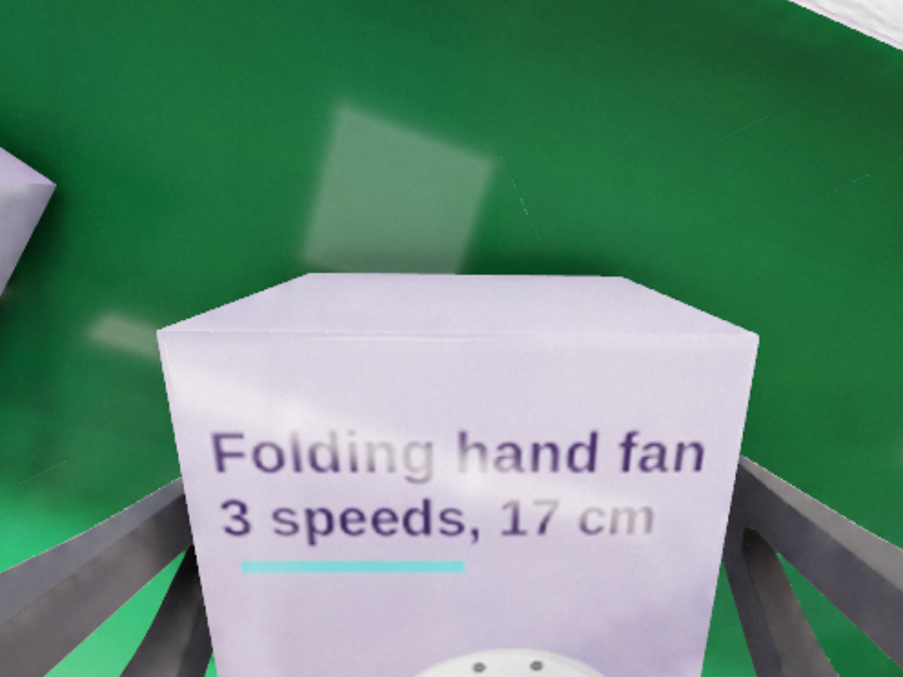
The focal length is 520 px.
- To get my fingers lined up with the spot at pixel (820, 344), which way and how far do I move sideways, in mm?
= right: 90
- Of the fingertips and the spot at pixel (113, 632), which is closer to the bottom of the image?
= The spot at pixel (113, 632)
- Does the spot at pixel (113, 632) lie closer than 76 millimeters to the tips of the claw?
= No
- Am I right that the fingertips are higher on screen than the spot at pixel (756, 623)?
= Yes
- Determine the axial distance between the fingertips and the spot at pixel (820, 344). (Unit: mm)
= 40
